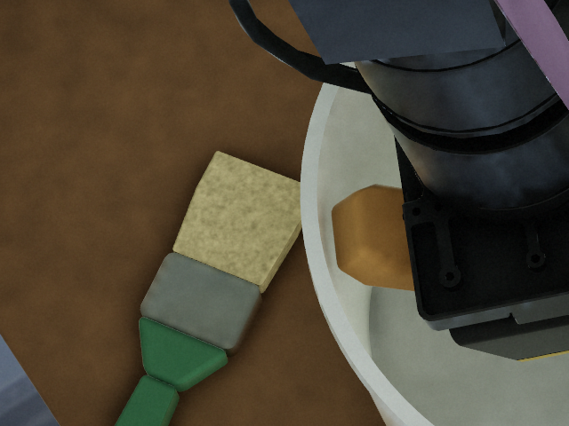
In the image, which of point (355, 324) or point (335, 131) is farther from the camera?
point (355, 324)

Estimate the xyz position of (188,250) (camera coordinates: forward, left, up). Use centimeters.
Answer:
(57.4, 3.7, -1.4)

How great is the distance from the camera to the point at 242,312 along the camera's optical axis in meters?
0.56

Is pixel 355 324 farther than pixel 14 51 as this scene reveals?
No

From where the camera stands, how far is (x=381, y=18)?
27.4cm

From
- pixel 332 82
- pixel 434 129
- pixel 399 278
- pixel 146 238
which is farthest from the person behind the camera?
pixel 146 238

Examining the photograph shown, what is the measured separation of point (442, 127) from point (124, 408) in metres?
0.25

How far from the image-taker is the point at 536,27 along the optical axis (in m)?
0.23

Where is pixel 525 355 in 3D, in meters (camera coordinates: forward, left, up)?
(0.447, -0.072, -0.042)

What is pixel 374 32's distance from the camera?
10.97 inches

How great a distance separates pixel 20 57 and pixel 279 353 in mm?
170

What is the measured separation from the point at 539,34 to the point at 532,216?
170 millimetres

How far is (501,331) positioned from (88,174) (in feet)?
0.76

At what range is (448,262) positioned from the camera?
394 millimetres

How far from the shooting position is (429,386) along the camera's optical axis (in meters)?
0.55

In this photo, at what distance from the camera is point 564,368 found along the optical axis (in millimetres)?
551

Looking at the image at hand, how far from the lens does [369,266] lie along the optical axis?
44.7 centimetres

